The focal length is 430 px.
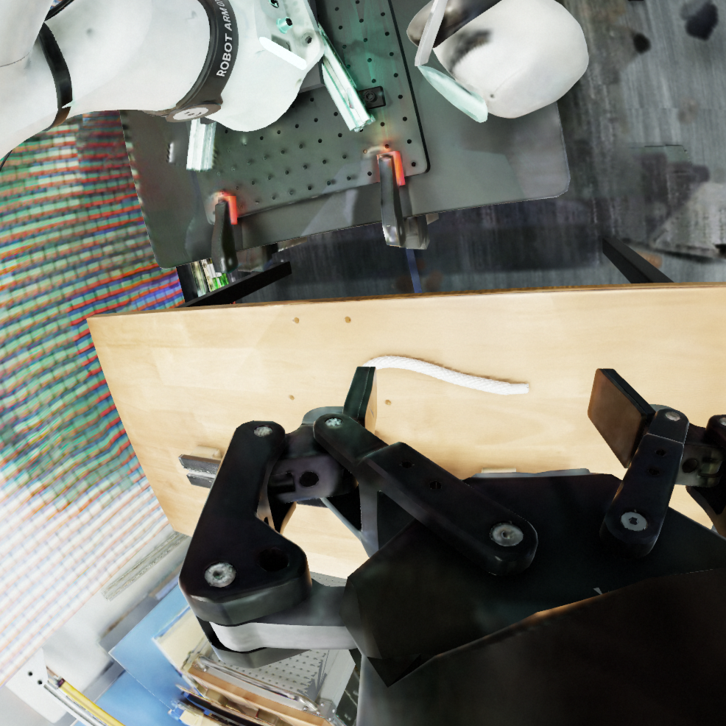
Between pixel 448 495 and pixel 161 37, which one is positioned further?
pixel 161 37

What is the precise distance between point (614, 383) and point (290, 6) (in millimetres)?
470

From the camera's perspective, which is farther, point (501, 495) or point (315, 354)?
point (315, 354)

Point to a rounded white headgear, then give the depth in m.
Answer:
[511,37], 0.223 m

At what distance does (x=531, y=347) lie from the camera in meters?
0.503

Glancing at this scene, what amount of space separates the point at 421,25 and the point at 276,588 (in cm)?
34.2

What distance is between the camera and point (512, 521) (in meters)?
0.071

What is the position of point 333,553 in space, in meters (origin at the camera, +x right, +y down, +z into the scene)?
(-0.064, 0.386, 0.815)

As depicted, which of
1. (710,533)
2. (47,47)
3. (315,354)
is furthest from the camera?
(315,354)

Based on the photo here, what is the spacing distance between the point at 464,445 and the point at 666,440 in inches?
20.61

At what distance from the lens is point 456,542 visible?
0.236 feet

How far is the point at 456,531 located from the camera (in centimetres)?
7.2

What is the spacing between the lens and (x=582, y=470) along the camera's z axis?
94 mm

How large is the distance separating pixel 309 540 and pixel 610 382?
798mm

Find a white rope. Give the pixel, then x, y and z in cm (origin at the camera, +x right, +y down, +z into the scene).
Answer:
[440, 371], at (9.9, 1.1, 54.5)

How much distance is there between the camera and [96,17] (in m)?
0.185

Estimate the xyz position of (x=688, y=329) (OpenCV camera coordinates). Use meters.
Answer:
(0.395, -0.032, 0.416)

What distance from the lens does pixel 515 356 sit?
51.4 cm

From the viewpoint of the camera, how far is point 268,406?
0.700 m
